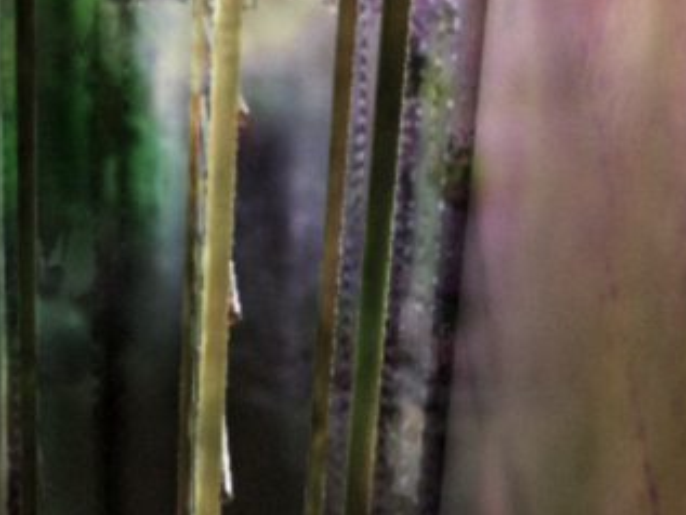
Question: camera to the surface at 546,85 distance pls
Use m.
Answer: 0.330 m

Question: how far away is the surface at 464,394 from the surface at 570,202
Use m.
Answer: 0.138 m

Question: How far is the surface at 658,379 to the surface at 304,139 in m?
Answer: 0.219 m

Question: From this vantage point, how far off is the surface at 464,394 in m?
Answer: 0.423 m

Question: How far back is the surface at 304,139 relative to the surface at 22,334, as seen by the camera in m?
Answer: 0.067 m

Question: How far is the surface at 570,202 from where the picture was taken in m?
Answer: 0.302 m

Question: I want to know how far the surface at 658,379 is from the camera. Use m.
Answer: 0.235 m

